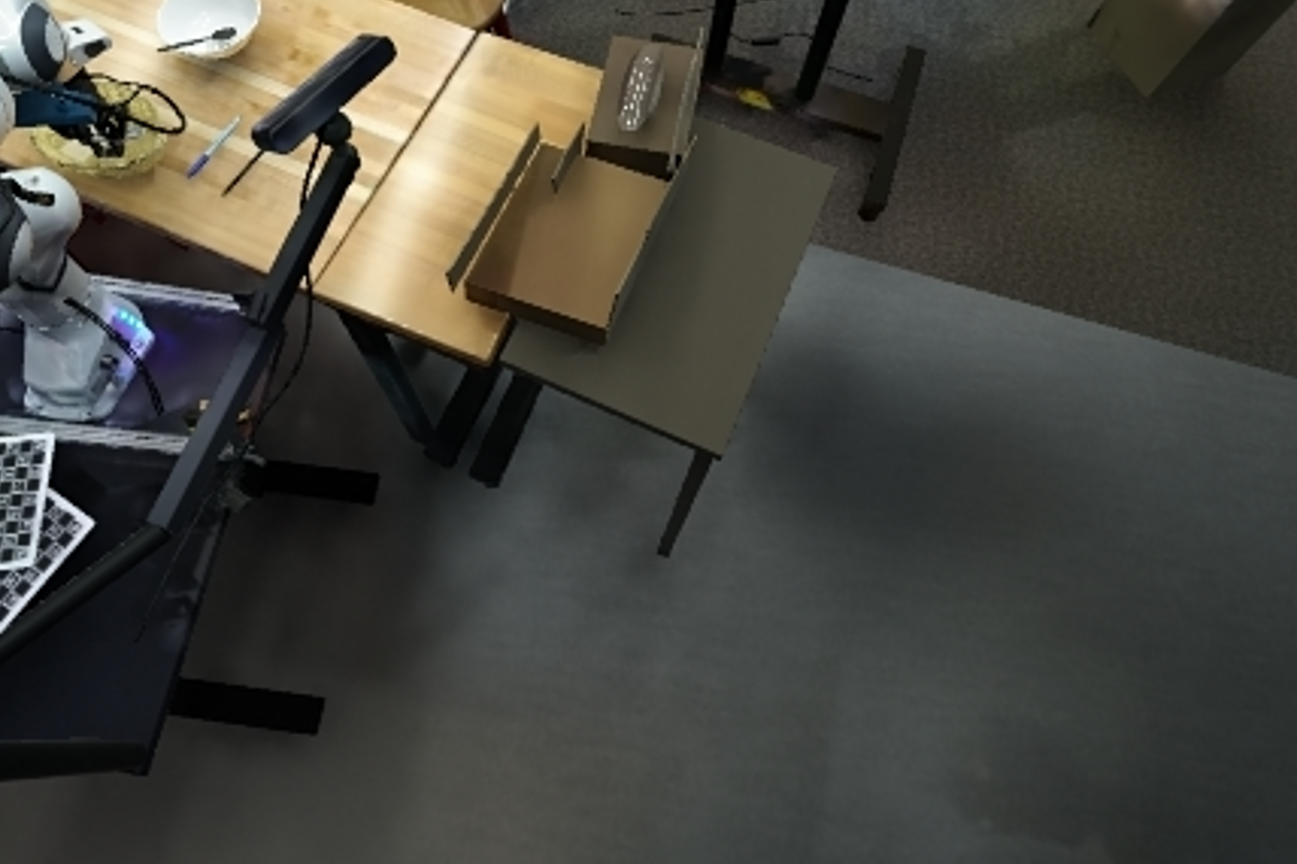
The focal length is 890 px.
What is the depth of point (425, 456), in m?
2.17
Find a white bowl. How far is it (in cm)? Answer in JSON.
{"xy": [177, 22], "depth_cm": 158.1}
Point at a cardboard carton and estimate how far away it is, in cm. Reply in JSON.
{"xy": [571, 262], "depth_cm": 136.5}
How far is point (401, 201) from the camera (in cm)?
148.1
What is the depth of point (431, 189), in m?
1.49
